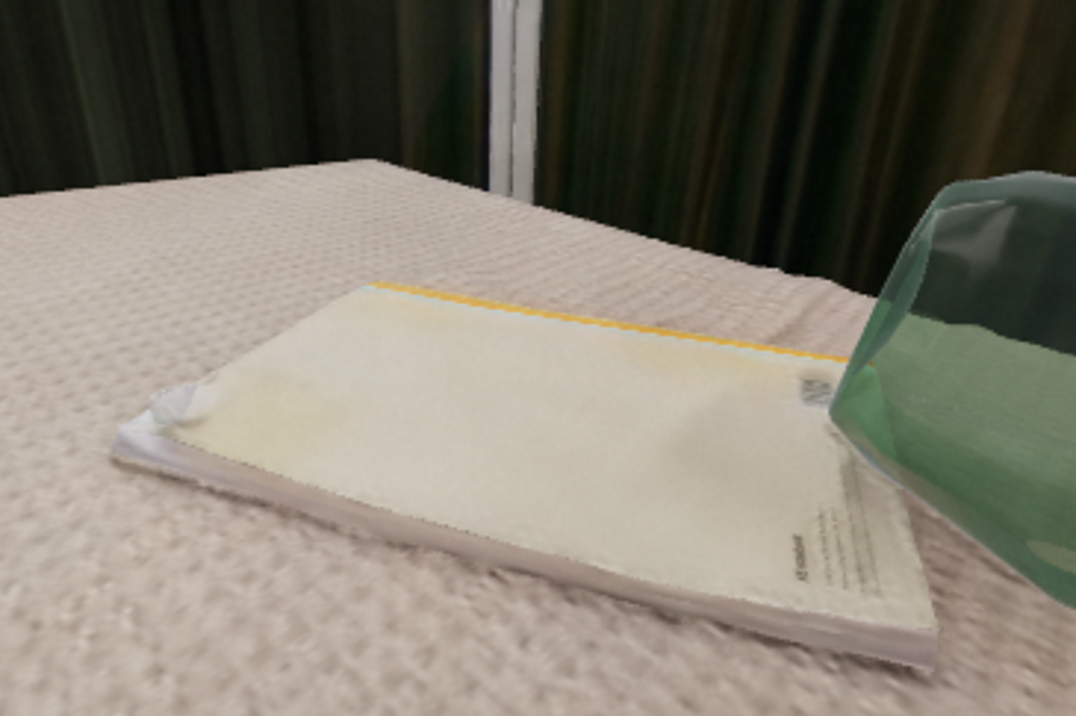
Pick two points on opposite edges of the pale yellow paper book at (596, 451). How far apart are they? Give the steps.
Actual size ≈ 21.0 cm
Endpoints: (212, 371), (907, 517)
Apparent size = √((907 − 212)² + (517 − 371)²) = 710 px
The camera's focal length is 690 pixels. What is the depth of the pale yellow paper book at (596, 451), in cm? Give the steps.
Depth = focal length × actual size / apparent size = 690 × 21.0 / 710 = 20.4 cm
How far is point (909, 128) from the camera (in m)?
0.492
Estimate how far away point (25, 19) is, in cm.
61.7
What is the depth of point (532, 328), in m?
0.274
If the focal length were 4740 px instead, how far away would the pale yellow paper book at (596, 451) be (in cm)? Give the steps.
Depth = focal length × actual size / apparent size = 4740 × 21.0 / 710 = 140.2 cm
